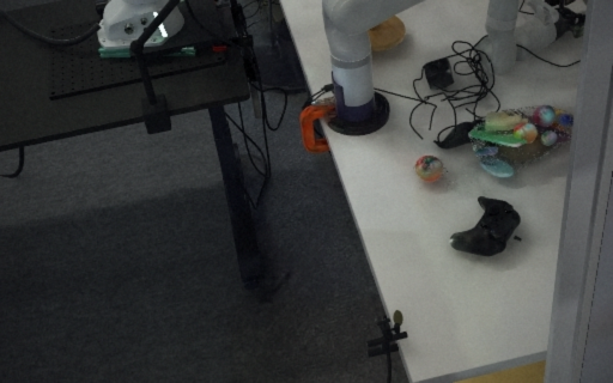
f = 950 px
**Question:** Depth estimate for the spot at pixel (598, 0), please.
**Answer:** 1.14 metres.

**Question:** Depth estimate for the small round toy near (432, 176), please.
**Answer:** 2.05 metres.

**Question:** Depth estimate for the black game controller near (498, 213), please.
**Answer:** 1.94 metres.

**Question:** Depth estimate for the colourful toys near (542, 137), please.
**Answer:** 2.06 metres.

**Question:** Depth estimate for the black adapter near (443, 78), please.
**Answer:** 2.28 metres.

**Question:** Depth estimate for the spot at pixel (20, 152), please.
**Answer:** 3.20 metres.

**Question:** Which sits in front relative to the camera, the spot at pixel (151, 363) or the spot at pixel (97, 193)?
**Answer:** The spot at pixel (151, 363).

